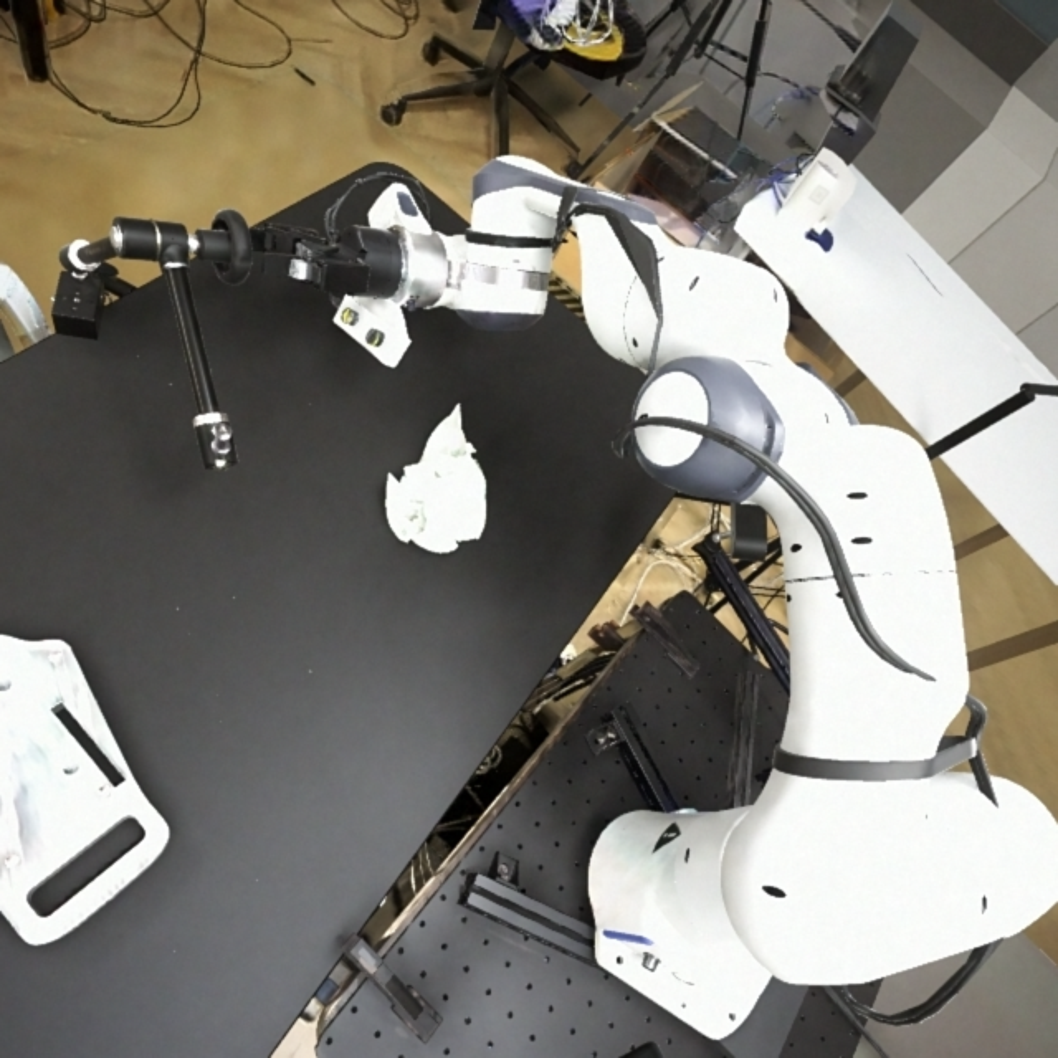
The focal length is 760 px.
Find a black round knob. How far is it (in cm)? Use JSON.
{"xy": [228, 266], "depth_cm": 78.7}
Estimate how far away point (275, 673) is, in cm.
80.4
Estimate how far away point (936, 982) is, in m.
0.928
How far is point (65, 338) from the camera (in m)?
0.880
